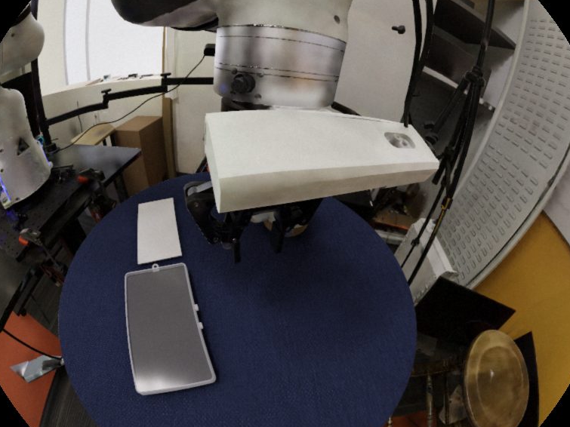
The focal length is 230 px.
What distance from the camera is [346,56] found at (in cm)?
80.9

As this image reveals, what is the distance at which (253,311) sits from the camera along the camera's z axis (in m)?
0.29

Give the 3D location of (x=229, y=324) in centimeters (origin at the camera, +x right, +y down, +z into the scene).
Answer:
(-7.3, 14.5, 26.8)

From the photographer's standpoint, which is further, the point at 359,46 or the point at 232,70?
the point at 359,46

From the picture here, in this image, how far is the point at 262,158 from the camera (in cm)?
7.6

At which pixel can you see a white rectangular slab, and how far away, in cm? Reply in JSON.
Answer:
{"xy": [161, 231], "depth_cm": 35.7}

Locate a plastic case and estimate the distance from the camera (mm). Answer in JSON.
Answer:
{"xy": [161, 343], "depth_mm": 207}

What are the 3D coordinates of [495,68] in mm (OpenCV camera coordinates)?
(1290, -892, 763)

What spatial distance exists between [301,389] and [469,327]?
1.02 m

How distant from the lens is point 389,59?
78.3cm

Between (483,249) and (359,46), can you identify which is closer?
(359,46)

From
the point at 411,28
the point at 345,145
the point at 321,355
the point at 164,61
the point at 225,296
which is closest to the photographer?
the point at 345,145

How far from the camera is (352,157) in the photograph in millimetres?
92

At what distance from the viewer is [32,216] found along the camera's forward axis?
27.8 cm

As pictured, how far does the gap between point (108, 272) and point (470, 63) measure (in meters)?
1.59

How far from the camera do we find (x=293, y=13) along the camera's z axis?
0.08m

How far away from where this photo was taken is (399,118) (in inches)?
37.56

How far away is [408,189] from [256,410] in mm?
1881

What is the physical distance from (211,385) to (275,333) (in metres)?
0.11

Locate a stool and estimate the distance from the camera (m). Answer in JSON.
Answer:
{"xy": [492, 360], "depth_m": 0.350}
